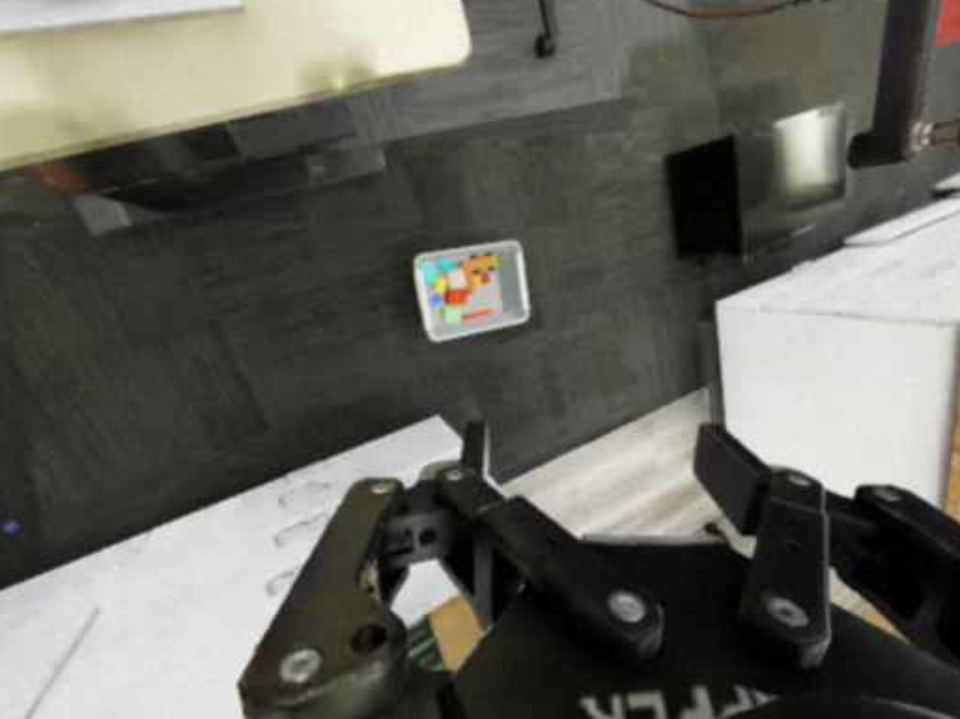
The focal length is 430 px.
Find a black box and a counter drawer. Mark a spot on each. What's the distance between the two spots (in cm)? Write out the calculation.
Black box: pixel (749, 187), depth: about 134.9 cm
Counter drawer: pixel (144, 578), depth: about 84.8 cm
Offset in the image plane: about 179.1 cm
Depth offset = 134.9 - 84.8 = 50.1 cm
Distance = sqrt(offset in the image plane^2 + depth offset^2) = sqrt(179.1^2 + 50.1^2) = 186.0 cm
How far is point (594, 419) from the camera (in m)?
1.671
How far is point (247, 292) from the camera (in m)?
1.118
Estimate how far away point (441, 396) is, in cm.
139.8
